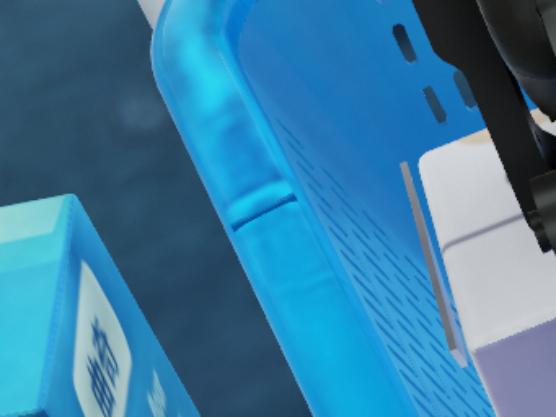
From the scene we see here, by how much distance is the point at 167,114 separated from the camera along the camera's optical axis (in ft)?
2.90

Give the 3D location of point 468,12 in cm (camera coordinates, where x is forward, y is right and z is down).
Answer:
(42.3, 2.3, -2.4)

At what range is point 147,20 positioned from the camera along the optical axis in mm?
915

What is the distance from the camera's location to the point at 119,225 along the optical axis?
862 millimetres

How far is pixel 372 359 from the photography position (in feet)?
2.11

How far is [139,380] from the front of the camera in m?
0.63

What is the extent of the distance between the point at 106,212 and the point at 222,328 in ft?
0.20

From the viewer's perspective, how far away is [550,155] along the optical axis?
1.435ft

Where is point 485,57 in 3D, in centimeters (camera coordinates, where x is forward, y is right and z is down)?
(42.6, 2.6, -1.9)

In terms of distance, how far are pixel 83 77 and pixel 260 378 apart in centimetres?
13.4

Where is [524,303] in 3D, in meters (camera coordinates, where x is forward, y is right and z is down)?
(0.462, 0.033, 0.013)

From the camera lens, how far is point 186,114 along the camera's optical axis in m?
0.71

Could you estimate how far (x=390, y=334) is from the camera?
67.5cm

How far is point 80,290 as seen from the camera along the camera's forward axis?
0.61 meters
